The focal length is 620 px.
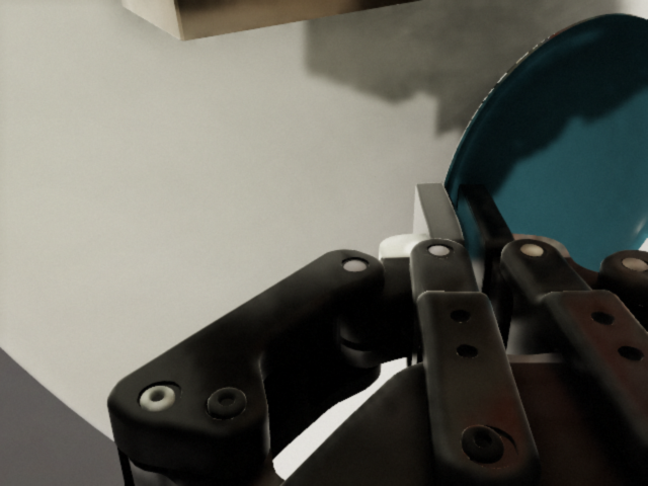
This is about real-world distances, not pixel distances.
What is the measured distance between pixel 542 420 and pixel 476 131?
93mm

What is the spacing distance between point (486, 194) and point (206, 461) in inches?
4.04

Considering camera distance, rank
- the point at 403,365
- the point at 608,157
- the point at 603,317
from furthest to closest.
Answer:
the point at 403,365 > the point at 608,157 > the point at 603,317

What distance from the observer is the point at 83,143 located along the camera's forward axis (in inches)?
6.09

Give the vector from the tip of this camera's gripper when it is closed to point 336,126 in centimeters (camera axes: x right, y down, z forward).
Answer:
(-3.0, -2.7, 1.5)

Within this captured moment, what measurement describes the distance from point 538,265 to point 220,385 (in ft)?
0.217

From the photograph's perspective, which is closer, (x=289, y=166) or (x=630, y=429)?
(x=630, y=429)

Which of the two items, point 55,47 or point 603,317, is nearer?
point 603,317

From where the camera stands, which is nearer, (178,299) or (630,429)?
(630,429)

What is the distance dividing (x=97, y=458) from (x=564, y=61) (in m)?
0.518

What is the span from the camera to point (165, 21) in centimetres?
11.1

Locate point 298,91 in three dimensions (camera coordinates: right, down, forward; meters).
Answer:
(-0.007, -0.043, 0.175)

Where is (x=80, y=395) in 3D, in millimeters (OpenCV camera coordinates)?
(-72, 45, 184)

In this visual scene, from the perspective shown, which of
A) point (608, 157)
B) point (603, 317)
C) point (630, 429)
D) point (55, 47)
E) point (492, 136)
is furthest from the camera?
point (608, 157)

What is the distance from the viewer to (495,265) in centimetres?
13.3

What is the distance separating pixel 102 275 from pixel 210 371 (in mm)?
91

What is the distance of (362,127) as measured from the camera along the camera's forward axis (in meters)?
0.190

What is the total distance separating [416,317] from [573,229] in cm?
11.9

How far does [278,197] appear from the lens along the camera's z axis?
187 millimetres

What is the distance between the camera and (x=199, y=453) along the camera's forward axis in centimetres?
8.3

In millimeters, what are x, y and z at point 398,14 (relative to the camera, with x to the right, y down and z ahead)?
(22, -66, 180)

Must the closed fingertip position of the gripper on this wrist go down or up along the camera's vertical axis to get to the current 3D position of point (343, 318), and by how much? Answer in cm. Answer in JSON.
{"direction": "down", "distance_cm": 2.3}

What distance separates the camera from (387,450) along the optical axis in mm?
82

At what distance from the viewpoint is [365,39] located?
0.178 metres

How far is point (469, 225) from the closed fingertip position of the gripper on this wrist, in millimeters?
18

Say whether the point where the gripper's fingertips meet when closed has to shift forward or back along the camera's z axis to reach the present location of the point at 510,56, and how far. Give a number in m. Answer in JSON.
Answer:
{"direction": "forward", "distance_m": 0.034}

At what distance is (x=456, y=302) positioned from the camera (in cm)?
10.1
